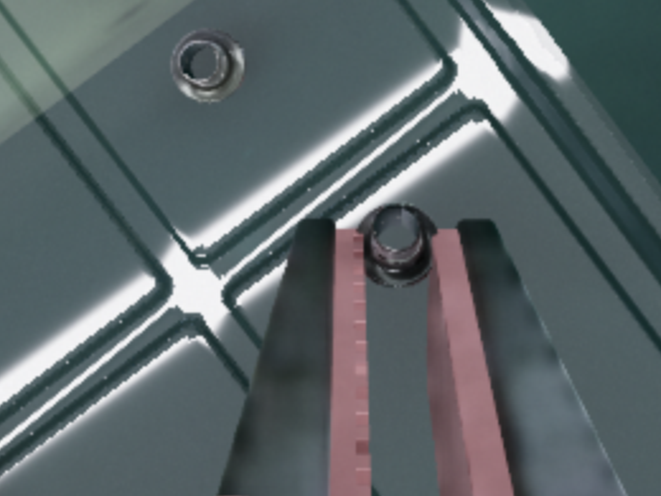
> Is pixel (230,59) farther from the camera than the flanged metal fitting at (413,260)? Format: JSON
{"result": true}
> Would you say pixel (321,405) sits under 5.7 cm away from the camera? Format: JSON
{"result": false}
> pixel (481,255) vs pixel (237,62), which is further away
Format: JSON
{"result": "pixel (237,62)"}
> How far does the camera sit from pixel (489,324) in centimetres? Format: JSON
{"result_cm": 11.3}
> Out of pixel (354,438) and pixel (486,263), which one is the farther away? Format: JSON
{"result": "pixel (486,263)"}
